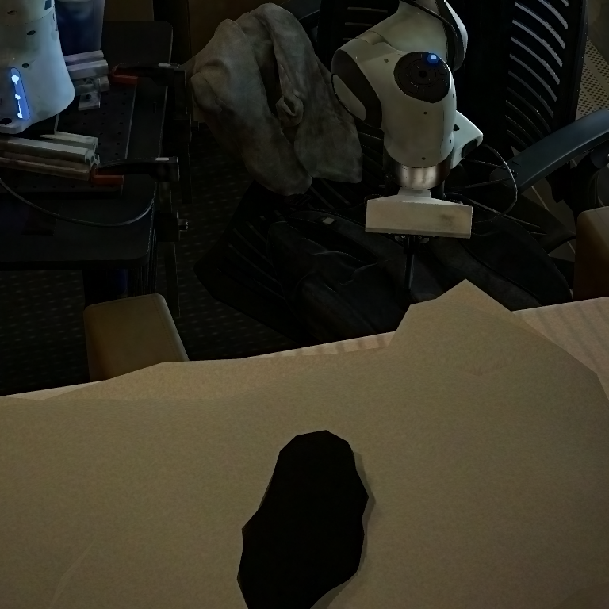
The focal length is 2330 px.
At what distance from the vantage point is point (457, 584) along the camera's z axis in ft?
5.77

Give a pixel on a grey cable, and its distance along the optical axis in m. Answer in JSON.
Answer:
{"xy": [150, 202], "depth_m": 3.046}

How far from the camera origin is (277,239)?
3337 millimetres

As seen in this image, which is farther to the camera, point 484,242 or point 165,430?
point 484,242

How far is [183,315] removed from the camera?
4.02 meters

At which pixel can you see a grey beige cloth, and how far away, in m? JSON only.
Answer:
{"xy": [235, 82], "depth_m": 3.385}

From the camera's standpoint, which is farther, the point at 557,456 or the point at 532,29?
the point at 532,29

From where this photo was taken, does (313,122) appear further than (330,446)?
Yes

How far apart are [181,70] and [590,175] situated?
0.59m

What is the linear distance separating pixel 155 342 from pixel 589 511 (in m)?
1.16

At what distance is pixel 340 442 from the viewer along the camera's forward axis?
6.148 feet

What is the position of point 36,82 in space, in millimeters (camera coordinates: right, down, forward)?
(-353, -294, 3078)

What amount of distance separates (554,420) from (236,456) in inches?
10.63

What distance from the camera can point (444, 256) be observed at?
10.747ft

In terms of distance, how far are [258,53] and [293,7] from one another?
0.409ft

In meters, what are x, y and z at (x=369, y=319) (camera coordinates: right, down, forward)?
(0.088, 0.020, 3.183)

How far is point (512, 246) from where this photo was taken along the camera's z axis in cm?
329.5

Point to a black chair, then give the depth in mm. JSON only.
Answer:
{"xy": [534, 148], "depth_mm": 3182}

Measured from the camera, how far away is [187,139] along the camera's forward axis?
10.897ft

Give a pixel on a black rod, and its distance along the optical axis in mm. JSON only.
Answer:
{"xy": [406, 288], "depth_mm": 3035}

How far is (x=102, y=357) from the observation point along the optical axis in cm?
289.0
